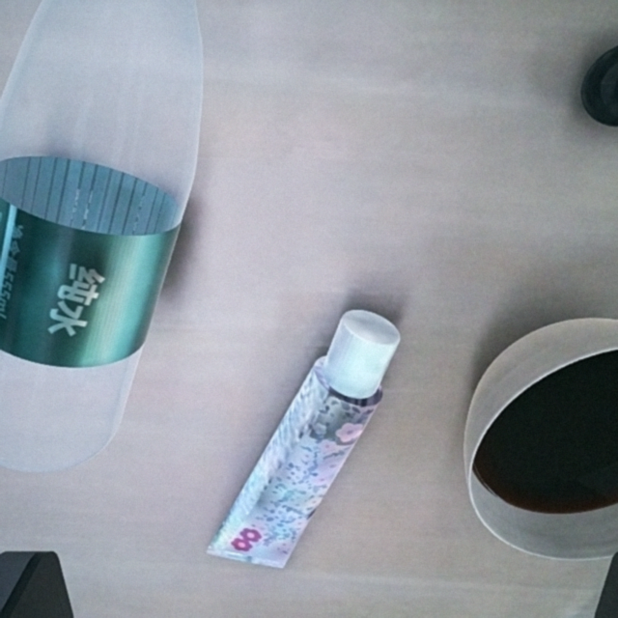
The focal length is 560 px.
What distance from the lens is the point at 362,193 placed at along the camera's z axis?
0.230 m

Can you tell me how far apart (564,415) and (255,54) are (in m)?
0.197

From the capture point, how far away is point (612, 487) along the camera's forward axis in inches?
10.42

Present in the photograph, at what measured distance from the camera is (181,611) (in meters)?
0.358

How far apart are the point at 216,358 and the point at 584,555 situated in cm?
19.3

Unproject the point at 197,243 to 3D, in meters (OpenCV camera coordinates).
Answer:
(-0.048, -0.028, 0.240)

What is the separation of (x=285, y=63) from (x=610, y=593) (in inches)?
7.47

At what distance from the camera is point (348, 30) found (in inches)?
7.94

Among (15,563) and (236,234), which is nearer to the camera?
(15,563)

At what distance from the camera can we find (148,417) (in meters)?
0.284

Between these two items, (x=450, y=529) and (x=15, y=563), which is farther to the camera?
(x=450, y=529)

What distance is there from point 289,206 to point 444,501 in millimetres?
193

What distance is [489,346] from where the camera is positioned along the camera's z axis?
0.267m

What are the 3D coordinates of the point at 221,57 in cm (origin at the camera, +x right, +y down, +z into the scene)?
(-3.2, -9.3, 20.5)

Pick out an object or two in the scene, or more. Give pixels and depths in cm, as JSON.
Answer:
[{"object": "floral toothpaste tube", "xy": [318, 458], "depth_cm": 26.0}]

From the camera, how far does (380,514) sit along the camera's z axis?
0.319m

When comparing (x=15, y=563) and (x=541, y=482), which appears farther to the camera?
(x=541, y=482)

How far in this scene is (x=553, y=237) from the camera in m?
0.241
